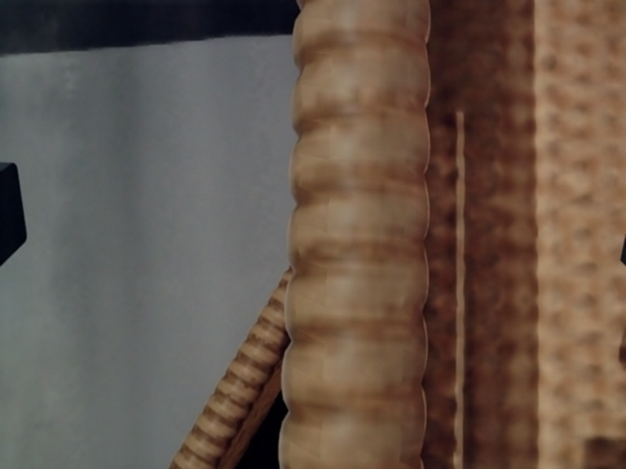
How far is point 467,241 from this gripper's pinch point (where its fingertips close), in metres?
0.099

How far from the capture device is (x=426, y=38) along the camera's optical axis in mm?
75

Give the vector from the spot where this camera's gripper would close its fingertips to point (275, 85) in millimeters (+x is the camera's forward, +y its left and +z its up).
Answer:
(237, 20, 67)

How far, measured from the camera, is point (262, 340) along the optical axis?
19.4 cm

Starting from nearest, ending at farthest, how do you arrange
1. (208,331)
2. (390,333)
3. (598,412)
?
(390,333) → (598,412) → (208,331)

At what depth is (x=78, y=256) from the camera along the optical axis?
1.061 feet

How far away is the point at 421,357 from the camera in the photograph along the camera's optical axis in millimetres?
69

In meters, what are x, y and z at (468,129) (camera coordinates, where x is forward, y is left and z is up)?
(0.192, -0.042, 0.029)

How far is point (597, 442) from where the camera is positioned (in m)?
0.179

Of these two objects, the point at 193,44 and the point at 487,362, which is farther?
the point at 193,44

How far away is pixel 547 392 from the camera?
7.13 inches

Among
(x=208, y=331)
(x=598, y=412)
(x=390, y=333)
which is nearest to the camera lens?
(x=390, y=333)

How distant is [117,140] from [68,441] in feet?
0.453

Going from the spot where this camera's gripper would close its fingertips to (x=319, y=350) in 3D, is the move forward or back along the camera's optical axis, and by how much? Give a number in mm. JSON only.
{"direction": "back", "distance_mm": 30}

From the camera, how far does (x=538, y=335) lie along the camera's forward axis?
0.183m

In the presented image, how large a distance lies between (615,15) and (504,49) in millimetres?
33

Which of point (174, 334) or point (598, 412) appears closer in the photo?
point (598, 412)

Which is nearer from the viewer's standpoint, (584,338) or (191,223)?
(584,338)

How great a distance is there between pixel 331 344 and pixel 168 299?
264 mm

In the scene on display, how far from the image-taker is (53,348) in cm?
31.7

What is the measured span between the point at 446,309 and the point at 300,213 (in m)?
0.123

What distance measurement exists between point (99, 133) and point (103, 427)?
13.5 centimetres

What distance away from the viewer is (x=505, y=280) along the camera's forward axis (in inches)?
7.33

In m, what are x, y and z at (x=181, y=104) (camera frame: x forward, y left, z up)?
(0.333, 0.062, 0.061)

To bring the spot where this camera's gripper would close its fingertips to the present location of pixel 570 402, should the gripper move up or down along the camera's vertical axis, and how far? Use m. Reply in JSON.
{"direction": "down", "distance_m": 0.047}

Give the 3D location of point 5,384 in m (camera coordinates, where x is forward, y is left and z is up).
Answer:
(0.315, 0.137, -0.067)

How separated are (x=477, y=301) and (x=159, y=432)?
0.182 metres
